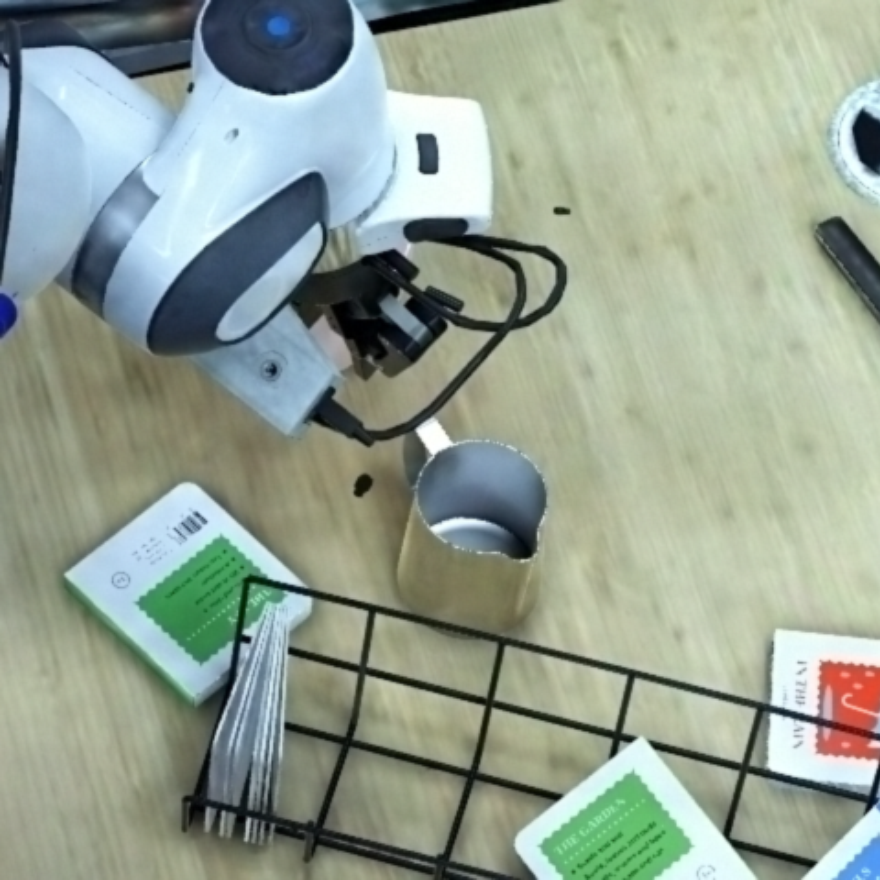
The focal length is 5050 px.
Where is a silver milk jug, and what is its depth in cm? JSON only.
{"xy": [490, 486], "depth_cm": 266.8}
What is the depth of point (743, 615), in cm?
268.8
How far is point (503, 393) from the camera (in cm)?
274.5
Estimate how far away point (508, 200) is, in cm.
281.3
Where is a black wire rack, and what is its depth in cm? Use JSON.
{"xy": [440, 871], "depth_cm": 254.2}
